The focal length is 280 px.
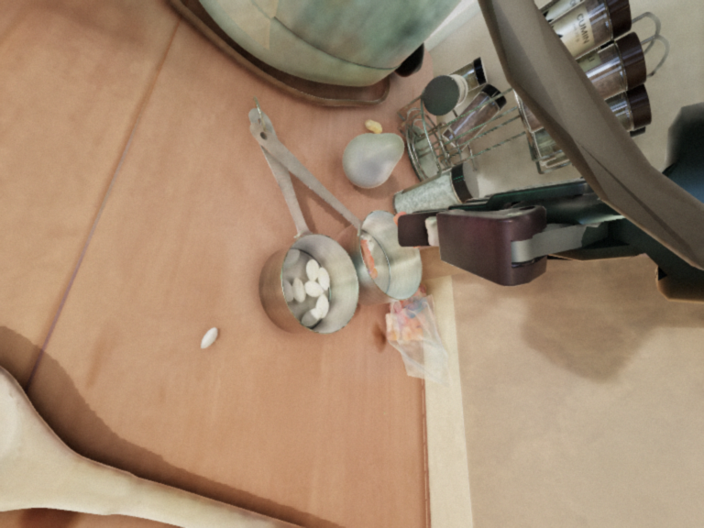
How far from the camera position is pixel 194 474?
14.9 centimetres

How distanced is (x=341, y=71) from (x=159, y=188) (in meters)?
0.206

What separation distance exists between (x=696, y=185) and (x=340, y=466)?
0.815ft

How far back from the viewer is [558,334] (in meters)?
0.253

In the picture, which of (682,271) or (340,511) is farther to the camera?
(340,511)

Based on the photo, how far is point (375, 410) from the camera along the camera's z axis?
25.6cm

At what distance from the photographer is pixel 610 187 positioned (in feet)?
0.095

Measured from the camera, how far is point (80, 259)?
134 millimetres

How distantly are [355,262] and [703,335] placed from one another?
0.253 m

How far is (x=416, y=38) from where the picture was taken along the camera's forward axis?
0.292 metres

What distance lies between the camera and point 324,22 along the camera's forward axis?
21.0 cm

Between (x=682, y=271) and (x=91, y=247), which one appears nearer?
(x=682, y=271)

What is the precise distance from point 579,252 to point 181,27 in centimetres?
27.4

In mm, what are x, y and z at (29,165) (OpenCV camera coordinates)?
(-146, -45, 128)

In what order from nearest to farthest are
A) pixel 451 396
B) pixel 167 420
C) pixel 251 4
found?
1. pixel 167 420
2. pixel 251 4
3. pixel 451 396

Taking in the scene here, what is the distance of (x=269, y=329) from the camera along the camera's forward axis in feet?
0.646

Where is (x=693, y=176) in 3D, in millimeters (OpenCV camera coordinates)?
(105, -27, 87)
